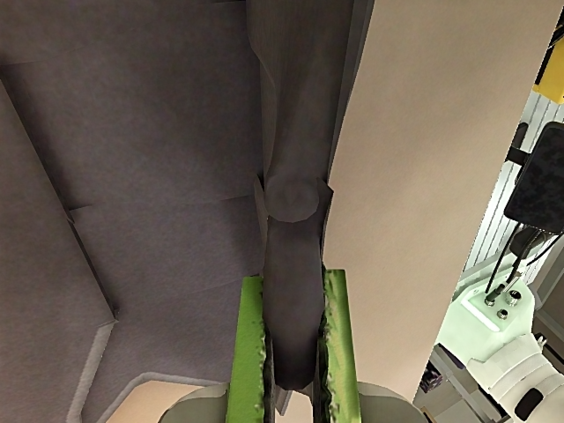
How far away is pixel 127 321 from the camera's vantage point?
0.233 meters

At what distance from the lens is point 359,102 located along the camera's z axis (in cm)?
22.1

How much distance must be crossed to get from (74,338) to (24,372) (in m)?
0.027

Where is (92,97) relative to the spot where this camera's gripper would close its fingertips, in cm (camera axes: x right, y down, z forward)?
(-6.2, -5.5, 4.0)

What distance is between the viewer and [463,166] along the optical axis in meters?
0.308

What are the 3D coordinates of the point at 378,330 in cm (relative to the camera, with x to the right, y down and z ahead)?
(8.7, 10.7, 42.2)

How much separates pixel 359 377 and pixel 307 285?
43.2 cm

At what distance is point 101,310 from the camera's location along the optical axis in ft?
0.699

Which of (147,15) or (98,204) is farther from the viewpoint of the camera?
(98,204)

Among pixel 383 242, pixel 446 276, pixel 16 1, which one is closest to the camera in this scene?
pixel 16 1

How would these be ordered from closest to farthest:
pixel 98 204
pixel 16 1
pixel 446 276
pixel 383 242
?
pixel 16 1, pixel 98 204, pixel 383 242, pixel 446 276

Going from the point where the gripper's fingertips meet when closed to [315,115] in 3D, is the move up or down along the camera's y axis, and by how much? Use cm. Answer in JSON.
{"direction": "up", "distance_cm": 3.7}

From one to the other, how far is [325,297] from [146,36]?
0.098 meters

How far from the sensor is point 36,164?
0.153m

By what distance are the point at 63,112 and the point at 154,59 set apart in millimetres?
34

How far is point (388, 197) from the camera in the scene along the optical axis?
288 millimetres

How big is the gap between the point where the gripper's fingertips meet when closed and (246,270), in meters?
0.138

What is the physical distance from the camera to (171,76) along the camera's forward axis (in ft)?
0.497

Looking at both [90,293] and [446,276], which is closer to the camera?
[90,293]

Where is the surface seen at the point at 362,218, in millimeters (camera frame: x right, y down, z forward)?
(50, 4, 288)

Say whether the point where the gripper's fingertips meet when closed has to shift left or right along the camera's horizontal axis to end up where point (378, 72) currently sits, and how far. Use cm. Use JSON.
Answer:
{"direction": "right", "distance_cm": 4.2}

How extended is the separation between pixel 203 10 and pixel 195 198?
2.96 inches

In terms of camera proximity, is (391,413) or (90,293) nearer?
(391,413)

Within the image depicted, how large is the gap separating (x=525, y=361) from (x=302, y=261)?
83.1 centimetres

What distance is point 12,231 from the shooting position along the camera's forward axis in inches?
6.48

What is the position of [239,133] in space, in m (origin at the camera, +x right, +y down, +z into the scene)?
(-0.016, -0.029, 0.175)

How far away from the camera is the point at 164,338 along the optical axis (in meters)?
0.258
